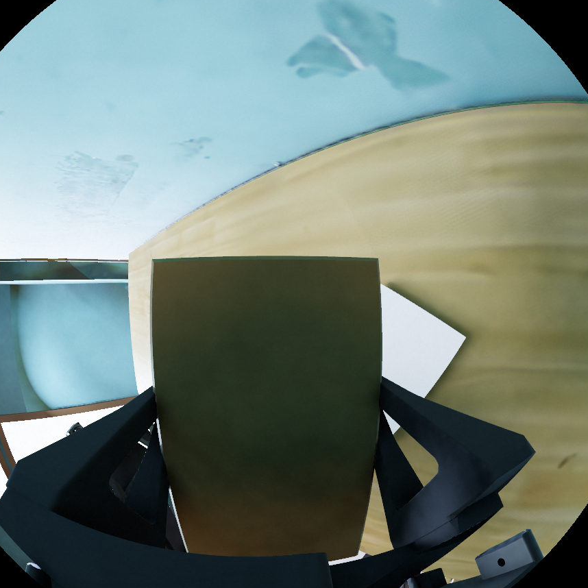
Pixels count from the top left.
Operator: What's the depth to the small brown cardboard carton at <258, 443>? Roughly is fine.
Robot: Approx. 8 cm.
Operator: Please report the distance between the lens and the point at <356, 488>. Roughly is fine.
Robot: Approx. 8 cm.
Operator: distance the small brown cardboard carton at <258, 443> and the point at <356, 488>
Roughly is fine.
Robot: Approx. 5 cm.
